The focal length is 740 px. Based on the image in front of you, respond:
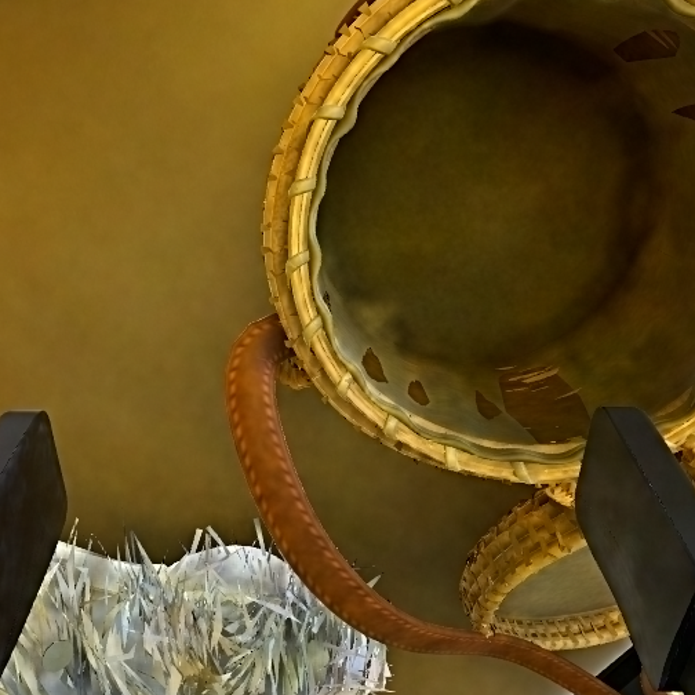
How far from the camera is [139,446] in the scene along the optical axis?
309 mm

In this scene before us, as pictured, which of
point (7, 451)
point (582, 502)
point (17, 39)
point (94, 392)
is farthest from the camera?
point (94, 392)

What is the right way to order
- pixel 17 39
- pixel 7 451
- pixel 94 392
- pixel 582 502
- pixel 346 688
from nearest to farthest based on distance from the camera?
pixel 7 451, pixel 582 502, pixel 346 688, pixel 17 39, pixel 94 392

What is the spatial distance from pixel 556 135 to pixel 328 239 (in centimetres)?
8.6

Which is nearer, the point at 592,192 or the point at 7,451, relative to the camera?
the point at 7,451

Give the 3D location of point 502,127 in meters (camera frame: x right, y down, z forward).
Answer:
(0.053, -0.075, 0.258)

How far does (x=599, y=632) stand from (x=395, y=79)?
0.23m

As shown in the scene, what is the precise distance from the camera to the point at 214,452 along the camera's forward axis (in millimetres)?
307

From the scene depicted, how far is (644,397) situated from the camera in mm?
206

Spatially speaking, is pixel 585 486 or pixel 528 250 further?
pixel 528 250

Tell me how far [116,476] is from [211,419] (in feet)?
0.17

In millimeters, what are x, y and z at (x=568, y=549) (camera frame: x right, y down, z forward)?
(62, 57, 208)

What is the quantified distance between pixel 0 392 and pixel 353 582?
19.2 cm

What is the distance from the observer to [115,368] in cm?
29.9

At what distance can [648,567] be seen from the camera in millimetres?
96

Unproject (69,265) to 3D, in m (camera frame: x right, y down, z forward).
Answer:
(-0.110, -0.032, 0.288)

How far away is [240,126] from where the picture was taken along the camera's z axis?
27.1 cm

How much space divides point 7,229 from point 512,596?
0.780ft

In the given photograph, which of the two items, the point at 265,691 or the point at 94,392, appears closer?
the point at 265,691

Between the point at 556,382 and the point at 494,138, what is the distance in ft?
0.28

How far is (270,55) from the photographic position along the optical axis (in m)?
0.27

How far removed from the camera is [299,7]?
0.26 meters

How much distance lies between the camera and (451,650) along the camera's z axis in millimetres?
244
